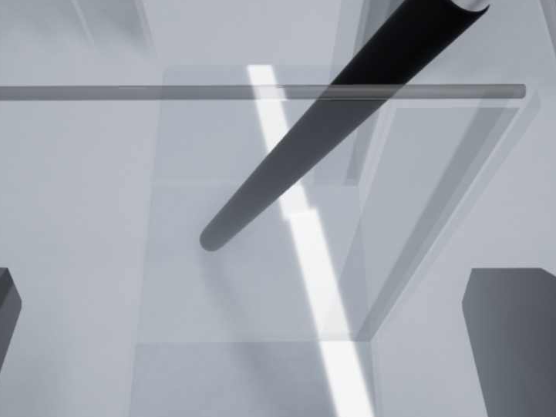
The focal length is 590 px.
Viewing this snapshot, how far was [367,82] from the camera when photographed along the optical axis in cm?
7.2

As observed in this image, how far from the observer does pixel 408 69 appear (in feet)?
0.22

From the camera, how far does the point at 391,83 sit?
7.1 cm

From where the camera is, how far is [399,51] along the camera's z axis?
66 millimetres

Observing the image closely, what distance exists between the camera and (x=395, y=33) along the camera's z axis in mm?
65

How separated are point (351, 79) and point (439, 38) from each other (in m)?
0.01

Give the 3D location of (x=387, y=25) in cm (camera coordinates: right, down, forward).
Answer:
(1.2, -2.1, 6.6)

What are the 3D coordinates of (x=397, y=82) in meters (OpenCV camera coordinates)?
(0.014, -0.015, 0.071)

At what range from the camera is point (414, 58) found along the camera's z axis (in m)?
0.07

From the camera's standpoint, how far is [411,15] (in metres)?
0.06

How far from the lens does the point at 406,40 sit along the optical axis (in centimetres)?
6.4

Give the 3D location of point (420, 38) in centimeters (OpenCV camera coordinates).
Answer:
(1.5, -1.8, 6.3)

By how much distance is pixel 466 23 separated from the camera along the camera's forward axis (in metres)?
0.06
